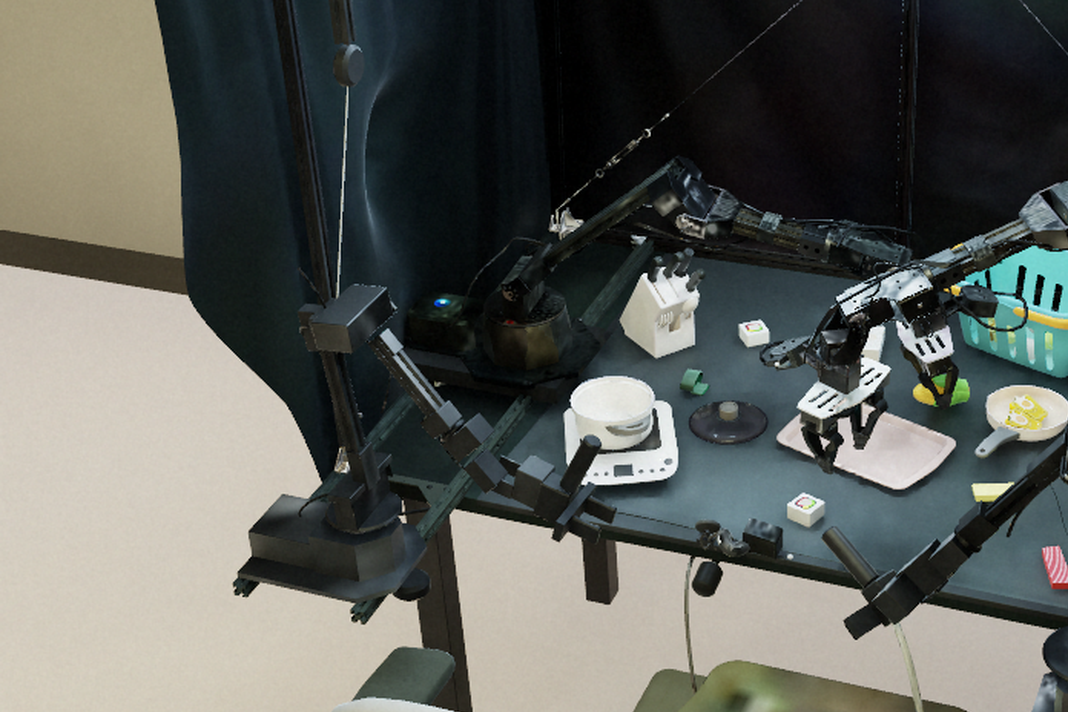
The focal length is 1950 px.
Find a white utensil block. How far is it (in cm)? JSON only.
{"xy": [637, 319], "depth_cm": 299.6}
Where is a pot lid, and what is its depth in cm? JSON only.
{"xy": [725, 424], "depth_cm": 279.7}
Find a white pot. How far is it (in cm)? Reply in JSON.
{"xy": [620, 407], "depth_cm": 279.9}
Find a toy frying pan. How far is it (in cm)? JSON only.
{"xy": [1062, 413], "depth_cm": 277.4}
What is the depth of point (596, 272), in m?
3.238
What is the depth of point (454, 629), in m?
3.023
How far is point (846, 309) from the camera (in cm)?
241.2
